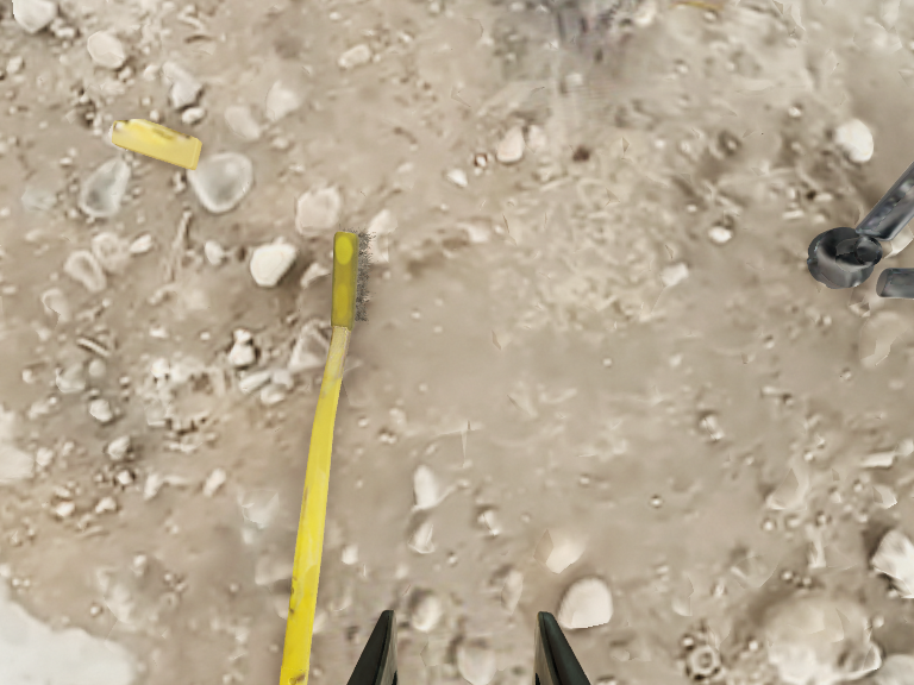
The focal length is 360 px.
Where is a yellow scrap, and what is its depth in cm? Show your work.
Location: (144, 137)
Opposite edges: (113, 127), (199, 154)
Span in pixels = √((199 − 113)² + (154 − 127)²) = 90 px
Real span ≈ 4.7 cm
Depth = focal length × real span / span in pixels = 360 × 4.7 / 90 = 18.8 cm
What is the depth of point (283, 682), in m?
0.177
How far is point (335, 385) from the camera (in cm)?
16.9
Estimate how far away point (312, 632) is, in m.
0.177
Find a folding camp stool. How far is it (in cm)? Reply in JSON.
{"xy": [843, 266], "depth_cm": 19.1}
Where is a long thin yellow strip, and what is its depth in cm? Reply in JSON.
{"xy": [313, 530], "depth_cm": 17.1}
